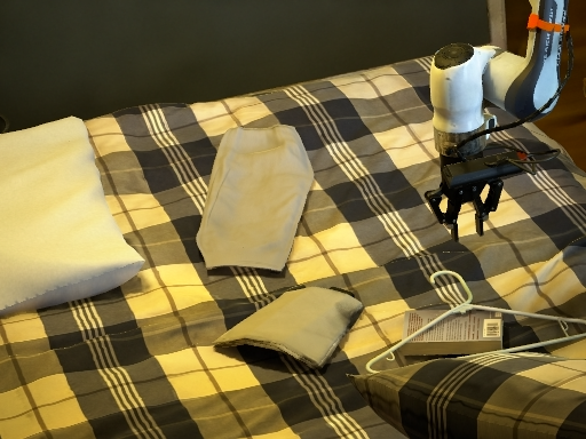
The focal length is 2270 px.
For this image, determine the depth of the long folded gray cloth at (253,200). Give it in m.

4.41 m.

Estimate the true distance between the white plastic hanger at (457,310) and the long folded gray cloth at (253,200). Give it in m.

0.61 m.

Of the two, the surface at (538,399) and the small folded gray cloth at (310,332), which one is farther back?

The small folded gray cloth at (310,332).

Does the surface at (419,173) or the surface at (2,412) sit farther from the camera?

The surface at (419,173).

the depth at the white plastic hanger at (457,310) in m?

3.96 m.

